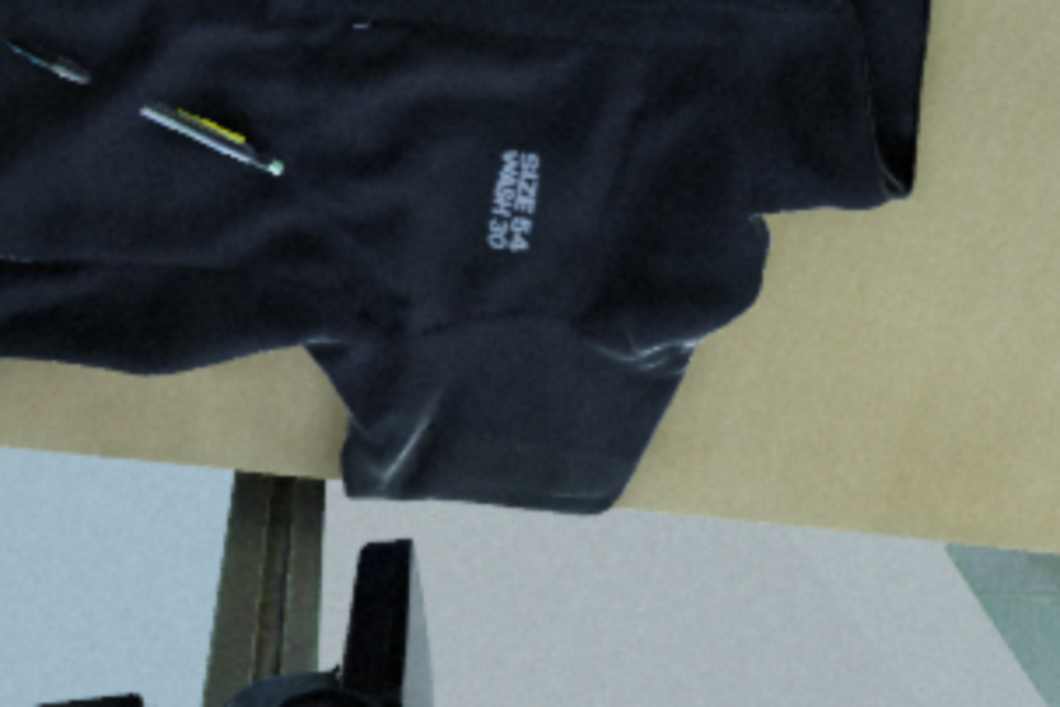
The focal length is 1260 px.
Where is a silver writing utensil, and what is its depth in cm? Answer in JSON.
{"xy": [180, 124], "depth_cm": 62.1}
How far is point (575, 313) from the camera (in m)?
0.685
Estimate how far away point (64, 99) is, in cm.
61.4
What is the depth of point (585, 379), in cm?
71.5
